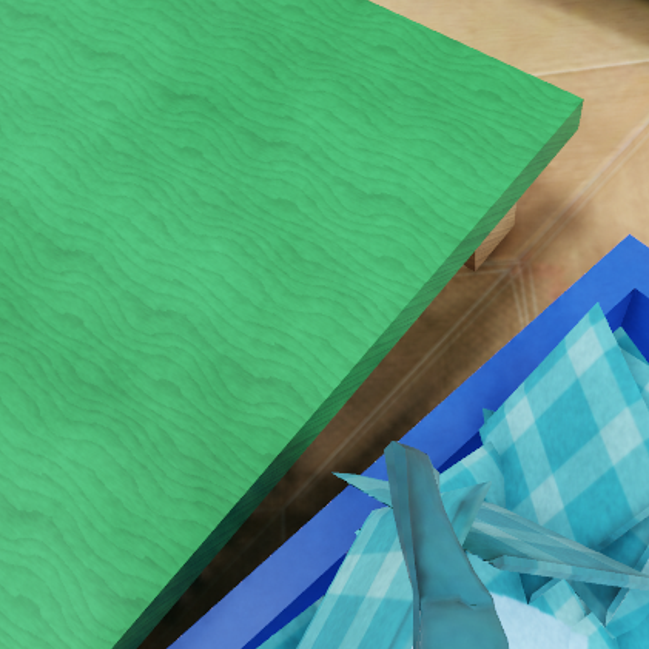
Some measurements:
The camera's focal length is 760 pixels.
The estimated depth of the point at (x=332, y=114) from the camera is 41 cm.
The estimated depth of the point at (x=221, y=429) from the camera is 33 cm.
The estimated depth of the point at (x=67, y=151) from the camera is 43 cm.
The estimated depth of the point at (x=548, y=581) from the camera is 26 cm.
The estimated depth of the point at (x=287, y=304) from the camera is 35 cm.
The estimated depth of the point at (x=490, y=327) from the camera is 43 cm.
